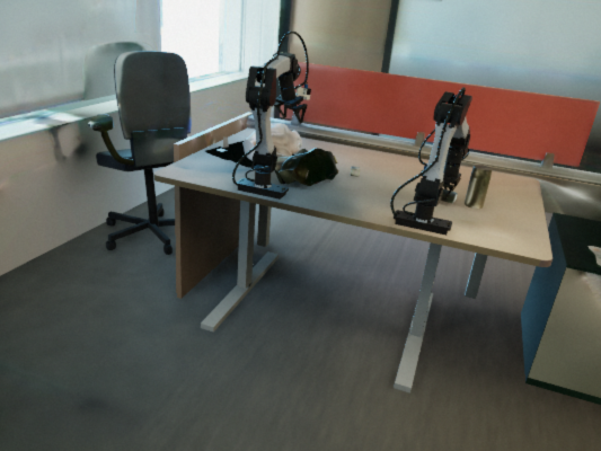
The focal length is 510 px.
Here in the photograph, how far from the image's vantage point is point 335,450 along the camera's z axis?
1811mm

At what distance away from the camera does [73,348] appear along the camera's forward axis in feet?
7.11

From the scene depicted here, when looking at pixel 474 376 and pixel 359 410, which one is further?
pixel 474 376

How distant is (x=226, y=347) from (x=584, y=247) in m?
1.58

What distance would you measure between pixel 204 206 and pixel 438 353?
1338mm

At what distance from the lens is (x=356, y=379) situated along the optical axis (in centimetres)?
215.5

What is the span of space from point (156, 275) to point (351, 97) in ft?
4.62

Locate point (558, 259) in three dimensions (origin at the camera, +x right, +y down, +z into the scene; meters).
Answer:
(1.071, 0.143, 2.137)

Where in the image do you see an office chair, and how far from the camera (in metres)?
(155, 103), 2.799 metres

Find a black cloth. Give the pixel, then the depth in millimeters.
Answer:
(235, 155), 2376 millimeters

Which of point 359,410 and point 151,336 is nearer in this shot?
point 359,410

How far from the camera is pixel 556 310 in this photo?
205.4 centimetres

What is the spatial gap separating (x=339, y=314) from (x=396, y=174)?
30.03 inches

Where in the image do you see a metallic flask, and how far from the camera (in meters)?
(479,197), 2.001 meters

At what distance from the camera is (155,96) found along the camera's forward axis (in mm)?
2792

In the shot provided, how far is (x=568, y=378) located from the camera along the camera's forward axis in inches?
84.39

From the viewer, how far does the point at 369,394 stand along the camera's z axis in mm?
2083

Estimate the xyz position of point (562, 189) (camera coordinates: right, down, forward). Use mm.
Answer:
(1241, -169, 2444)

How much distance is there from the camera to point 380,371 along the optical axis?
221.4 cm

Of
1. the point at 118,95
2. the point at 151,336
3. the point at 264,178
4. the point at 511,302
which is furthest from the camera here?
the point at 511,302
